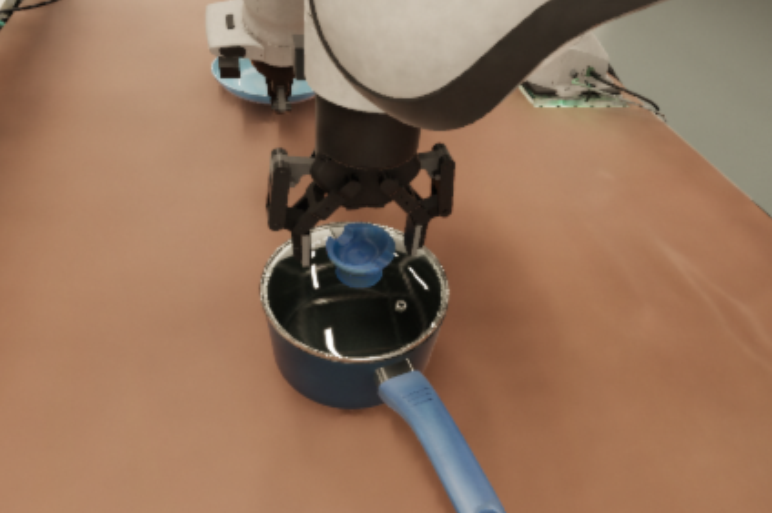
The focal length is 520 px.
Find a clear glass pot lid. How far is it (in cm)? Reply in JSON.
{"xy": [401, 302], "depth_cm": 46.3}
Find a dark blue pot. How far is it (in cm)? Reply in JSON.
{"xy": [319, 377], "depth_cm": 44.6}
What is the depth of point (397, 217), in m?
0.710
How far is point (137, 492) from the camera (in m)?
0.409
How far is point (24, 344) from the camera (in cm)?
48.5
